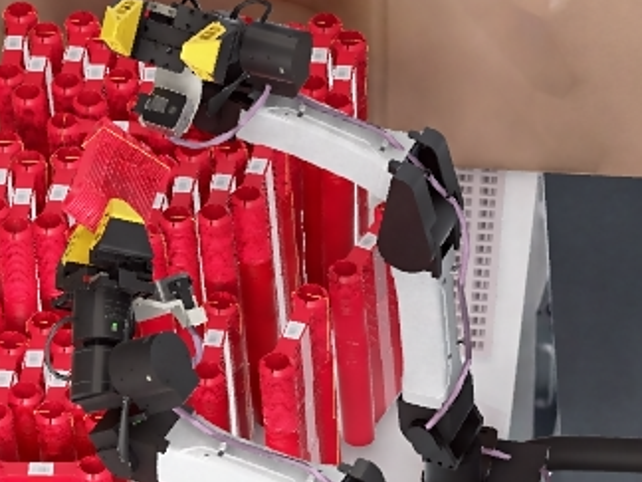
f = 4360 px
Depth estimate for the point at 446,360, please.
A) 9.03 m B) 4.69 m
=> B) 4.69 m
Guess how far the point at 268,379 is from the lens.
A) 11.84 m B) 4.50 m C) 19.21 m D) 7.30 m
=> B) 4.50 m
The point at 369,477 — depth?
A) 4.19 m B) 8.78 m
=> A) 4.19 m
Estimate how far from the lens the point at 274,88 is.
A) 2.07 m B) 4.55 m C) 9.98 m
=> B) 4.55 m
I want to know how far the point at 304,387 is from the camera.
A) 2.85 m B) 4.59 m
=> B) 4.59 m
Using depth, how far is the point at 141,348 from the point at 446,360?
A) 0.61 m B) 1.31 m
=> A) 0.61 m
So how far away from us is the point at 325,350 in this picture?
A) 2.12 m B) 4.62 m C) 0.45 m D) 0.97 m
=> B) 4.62 m
